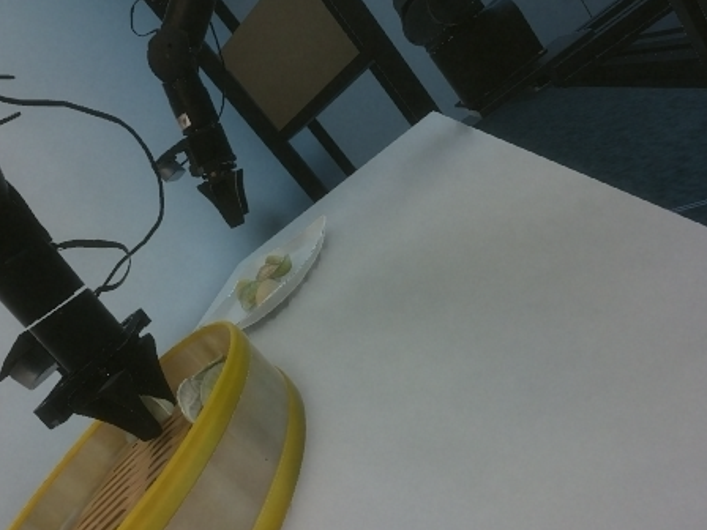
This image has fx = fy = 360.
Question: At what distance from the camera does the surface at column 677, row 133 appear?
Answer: 1713 mm

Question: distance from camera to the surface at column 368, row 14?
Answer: 1326 mm

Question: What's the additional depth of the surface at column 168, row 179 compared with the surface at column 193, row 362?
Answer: 118 mm

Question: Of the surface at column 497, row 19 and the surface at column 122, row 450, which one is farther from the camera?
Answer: The surface at column 497, row 19

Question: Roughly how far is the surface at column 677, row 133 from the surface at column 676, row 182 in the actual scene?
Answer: 326 mm

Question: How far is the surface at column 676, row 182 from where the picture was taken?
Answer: 1501 mm

